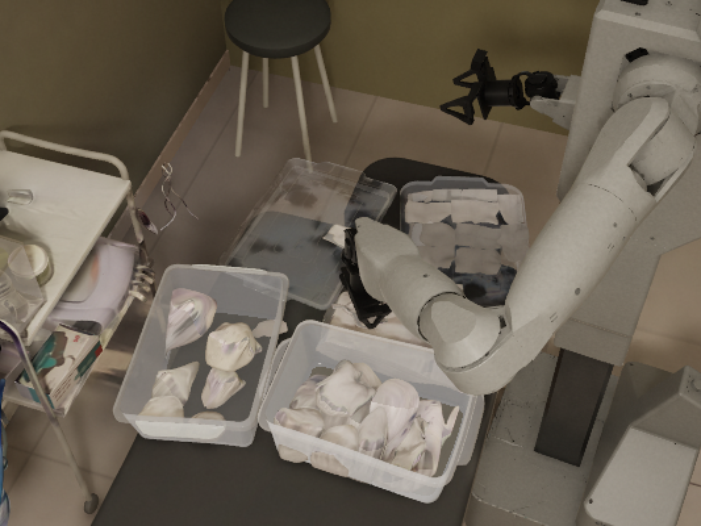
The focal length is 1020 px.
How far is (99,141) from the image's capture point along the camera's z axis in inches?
124.21

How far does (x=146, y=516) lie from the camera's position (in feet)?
6.368

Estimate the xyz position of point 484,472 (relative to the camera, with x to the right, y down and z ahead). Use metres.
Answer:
(0.344, 0.537, 2.612)

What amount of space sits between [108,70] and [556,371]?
5.416ft

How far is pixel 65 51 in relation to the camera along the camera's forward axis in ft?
9.306

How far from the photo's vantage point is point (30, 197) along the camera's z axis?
247.1 cm

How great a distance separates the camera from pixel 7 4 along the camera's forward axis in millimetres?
2522

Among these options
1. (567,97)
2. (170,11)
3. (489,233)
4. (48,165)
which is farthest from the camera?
(170,11)

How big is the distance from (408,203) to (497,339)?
0.981m

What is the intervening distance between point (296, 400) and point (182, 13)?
1.926 metres

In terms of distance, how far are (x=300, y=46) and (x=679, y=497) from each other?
1.775m

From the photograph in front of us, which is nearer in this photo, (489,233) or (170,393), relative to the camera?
(170,393)

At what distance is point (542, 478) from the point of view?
260.1cm

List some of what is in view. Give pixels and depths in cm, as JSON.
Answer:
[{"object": "cart", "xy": [58, 208], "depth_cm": 246.3}]

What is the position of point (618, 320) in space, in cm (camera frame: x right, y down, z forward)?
(55.1, 11.7, 209.6)

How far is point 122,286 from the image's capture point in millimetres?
2620

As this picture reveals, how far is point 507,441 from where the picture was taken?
267.0cm

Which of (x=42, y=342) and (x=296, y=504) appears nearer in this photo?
(x=296, y=504)
